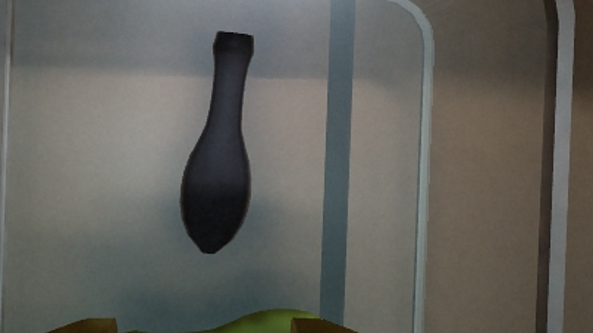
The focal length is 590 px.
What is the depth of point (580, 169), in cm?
13.8
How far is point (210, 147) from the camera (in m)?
0.127
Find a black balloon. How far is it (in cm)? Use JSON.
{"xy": [216, 167], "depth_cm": 12.6}
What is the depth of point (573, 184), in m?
0.138
